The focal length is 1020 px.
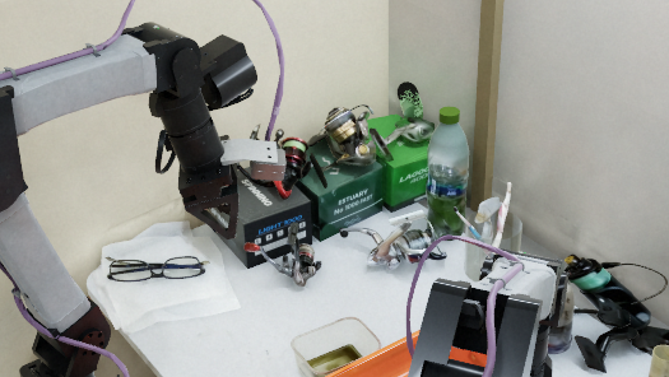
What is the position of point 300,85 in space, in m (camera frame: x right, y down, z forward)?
(-0.057, -0.169, 1.683)

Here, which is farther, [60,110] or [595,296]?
[595,296]

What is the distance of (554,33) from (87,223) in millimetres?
746

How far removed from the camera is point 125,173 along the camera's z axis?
1.551 metres

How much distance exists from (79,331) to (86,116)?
1.298 feet

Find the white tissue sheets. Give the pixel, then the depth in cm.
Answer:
(176, 238), 163.4 cm

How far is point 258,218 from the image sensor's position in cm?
153.6

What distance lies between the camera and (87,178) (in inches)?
59.63

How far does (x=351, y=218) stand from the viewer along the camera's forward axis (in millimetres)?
1647

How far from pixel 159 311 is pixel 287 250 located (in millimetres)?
227

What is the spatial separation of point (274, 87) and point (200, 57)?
0.493m

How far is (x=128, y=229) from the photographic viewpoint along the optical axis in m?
1.600

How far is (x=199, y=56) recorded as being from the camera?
1.160m

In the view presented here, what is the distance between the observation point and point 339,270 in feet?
5.114

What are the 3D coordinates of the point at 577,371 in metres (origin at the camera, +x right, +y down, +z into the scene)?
(0.324, 0.243, 1.357)

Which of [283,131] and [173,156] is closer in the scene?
[173,156]

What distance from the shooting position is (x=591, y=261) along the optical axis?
4.453 feet

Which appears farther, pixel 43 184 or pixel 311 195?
pixel 311 195

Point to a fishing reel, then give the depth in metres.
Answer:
(412, 251), 1.533 metres
